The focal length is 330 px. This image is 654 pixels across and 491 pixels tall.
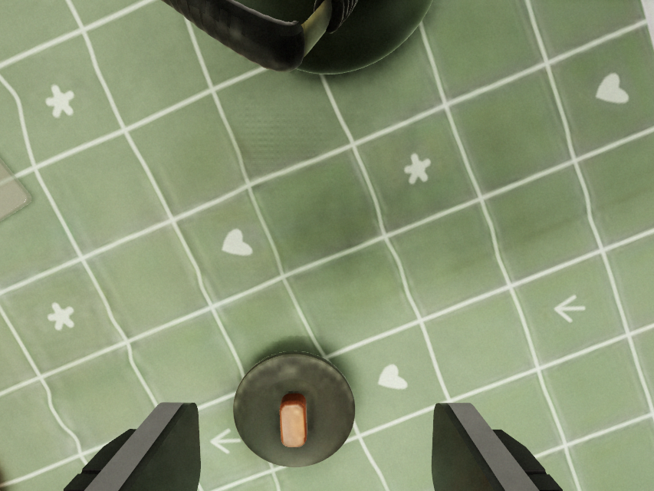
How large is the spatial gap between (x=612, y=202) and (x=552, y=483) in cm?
16.0

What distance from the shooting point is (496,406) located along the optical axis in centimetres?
17.4

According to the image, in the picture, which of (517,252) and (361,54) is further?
(517,252)

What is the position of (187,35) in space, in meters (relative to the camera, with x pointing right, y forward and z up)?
(-0.064, 0.149, 0.096)

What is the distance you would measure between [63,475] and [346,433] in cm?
15.7

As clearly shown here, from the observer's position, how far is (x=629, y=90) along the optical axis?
155 mm

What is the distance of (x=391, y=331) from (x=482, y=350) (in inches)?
1.92

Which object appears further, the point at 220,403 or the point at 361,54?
the point at 220,403

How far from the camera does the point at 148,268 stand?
162mm

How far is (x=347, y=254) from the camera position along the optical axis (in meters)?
0.16

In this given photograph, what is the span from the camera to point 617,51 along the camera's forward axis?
0.503ft

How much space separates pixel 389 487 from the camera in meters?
0.18

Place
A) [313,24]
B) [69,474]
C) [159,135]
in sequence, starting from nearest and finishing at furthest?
[313,24]
[159,135]
[69,474]

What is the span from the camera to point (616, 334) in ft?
0.56

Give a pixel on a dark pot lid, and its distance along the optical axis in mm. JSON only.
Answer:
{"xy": [293, 420], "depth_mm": 147}

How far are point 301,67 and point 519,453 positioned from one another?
14.6cm

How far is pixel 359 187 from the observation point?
6.26 inches

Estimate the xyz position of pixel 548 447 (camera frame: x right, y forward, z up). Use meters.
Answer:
(0.119, 0.177, -0.109)
